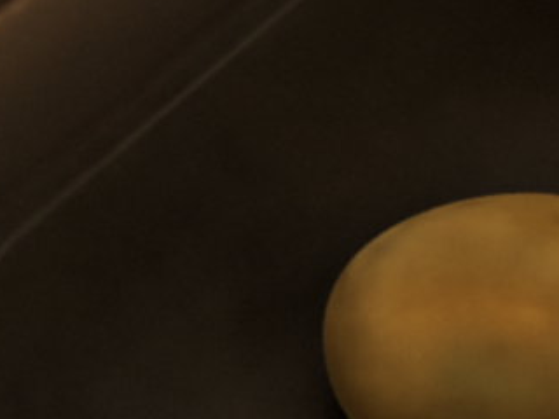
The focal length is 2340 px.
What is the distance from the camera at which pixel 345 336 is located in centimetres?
30.2

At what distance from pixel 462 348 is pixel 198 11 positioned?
2.47 inches

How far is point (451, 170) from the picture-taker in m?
0.334

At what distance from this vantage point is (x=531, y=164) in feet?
1.099

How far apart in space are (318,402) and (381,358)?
0.083 ft

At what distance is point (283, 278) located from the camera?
0.326m

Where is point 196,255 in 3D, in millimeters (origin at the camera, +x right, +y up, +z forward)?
(-12, -6, 326)

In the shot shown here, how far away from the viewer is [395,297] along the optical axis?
29.9cm

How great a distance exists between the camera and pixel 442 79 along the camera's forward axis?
337 mm

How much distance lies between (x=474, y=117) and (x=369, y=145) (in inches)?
0.62

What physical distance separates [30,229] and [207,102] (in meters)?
0.031

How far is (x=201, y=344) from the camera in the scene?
322mm

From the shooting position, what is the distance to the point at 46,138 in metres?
0.316

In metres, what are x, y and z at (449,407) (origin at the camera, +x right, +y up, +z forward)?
(0.021, -0.025, 0.297)
